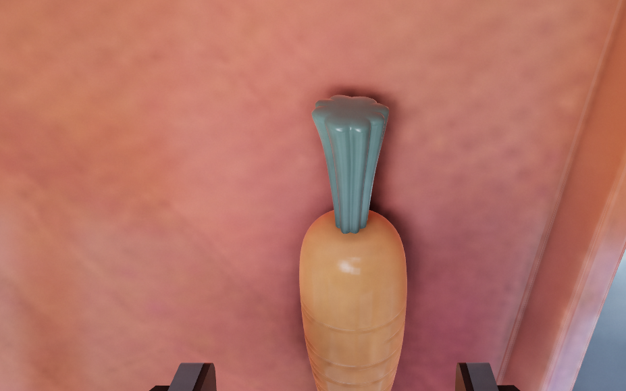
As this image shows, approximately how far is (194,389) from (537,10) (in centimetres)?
12.0

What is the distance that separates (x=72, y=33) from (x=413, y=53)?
86mm

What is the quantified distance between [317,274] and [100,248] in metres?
0.071

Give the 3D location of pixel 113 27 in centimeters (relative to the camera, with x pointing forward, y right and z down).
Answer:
(20.3, -4.9, -4.2)

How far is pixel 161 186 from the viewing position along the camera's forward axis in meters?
0.227

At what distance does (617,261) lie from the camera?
21.5 centimetres

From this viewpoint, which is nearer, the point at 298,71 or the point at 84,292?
the point at 298,71

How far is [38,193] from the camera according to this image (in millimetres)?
230

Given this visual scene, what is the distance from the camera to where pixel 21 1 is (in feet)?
0.660

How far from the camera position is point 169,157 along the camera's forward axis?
222mm

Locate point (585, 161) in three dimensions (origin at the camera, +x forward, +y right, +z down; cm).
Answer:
(21.1, 7.3, -0.9)

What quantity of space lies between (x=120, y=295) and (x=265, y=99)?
81 millimetres

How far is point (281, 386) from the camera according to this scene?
26.5 cm

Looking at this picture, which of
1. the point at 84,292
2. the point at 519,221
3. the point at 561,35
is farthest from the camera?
the point at 84,292

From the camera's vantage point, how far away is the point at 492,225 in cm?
22.8

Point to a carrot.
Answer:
(335, 319)

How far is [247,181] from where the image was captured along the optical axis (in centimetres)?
22.4

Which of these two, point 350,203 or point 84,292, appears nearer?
point 350,203
